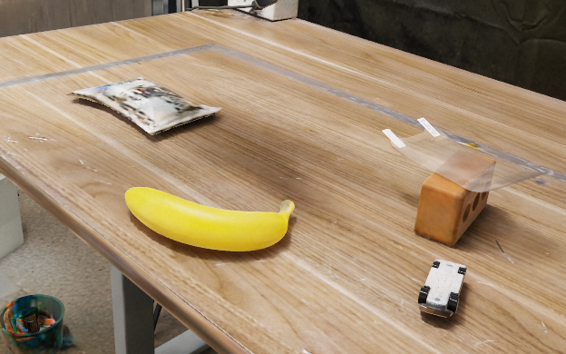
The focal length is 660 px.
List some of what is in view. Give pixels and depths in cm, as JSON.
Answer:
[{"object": "orange-brown brick", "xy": [451, 212], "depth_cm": 60.1}, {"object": "round tub", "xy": [45, 341], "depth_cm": 162.3}, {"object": "yellow banana", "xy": [202, 229], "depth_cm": 56.3}]

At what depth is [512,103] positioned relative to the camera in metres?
0.981

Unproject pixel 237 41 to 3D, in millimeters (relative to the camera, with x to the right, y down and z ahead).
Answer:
(-82, -241, 1175)

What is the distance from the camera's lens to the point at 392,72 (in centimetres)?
107.6

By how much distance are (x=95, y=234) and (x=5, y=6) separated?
6.469ft

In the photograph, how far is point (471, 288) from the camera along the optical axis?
56.0 cm

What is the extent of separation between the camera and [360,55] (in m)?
1.146

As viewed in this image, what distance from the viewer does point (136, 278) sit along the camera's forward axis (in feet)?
1.865

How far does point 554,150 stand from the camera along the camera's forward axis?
0.834 meters

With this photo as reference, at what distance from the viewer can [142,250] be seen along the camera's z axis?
22.77 inches

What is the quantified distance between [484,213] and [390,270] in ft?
0.516

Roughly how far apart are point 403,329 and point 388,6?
843mm

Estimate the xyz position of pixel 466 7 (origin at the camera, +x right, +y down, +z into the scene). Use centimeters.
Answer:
(31.4, -28.9, 112.5)

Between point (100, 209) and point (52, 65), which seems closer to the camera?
point (100, 209)

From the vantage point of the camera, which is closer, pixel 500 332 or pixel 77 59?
pixel 500 332

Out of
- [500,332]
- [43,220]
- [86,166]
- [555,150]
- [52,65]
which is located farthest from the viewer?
[43,220]

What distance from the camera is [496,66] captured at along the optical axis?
1117 mm

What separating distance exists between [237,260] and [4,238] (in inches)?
64.75
